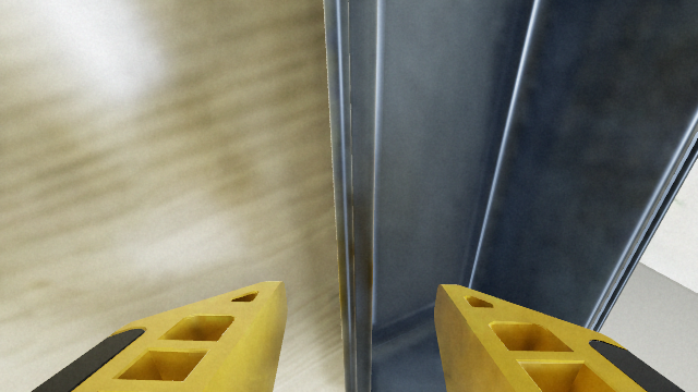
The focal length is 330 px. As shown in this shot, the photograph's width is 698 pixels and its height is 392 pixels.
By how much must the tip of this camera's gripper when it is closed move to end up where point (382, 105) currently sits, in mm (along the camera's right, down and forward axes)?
(8, -59, 17)

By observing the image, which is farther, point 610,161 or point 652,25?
point 610,161

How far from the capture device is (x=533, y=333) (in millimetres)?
69

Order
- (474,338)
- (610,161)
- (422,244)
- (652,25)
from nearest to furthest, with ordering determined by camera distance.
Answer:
(474,338) → (652,25) → (610,161) → (422,244)

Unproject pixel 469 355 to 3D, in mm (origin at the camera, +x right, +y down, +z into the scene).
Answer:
(24, 32, 67)

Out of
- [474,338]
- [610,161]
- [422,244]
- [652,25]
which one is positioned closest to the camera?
[474,338]

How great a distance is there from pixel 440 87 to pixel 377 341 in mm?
134

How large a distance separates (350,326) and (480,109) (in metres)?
0.10

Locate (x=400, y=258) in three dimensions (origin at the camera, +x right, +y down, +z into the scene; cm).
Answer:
(2.4, 2.9, 15.3)

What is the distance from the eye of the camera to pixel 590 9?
0.11 meters

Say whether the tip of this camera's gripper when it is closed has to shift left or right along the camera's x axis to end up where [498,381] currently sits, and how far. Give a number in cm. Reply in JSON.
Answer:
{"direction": "right", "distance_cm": 2.2}

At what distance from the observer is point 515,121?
14.2cm

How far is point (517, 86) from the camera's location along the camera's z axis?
13.6 centimetres

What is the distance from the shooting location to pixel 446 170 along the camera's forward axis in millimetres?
139

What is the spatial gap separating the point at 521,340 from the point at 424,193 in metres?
0.08

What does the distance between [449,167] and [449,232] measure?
3.7 cm

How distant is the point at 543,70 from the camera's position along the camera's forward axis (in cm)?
12.8

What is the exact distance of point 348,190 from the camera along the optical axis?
0.05 metres

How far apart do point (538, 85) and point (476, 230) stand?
0.243 feet

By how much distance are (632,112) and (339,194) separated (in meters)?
0.12

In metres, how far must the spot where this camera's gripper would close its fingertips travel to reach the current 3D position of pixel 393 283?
0.07

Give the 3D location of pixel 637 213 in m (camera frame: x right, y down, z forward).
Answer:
(0.107, 0.007, 0.123)

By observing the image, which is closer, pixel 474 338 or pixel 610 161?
pixel 474 338

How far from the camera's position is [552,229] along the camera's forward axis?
14.8cm

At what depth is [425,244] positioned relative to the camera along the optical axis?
0.16 metres

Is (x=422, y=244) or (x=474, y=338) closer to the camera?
(x=474, y=338)

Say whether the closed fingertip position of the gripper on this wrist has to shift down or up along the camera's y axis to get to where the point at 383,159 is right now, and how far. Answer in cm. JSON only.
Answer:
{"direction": "up", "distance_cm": 4.2}
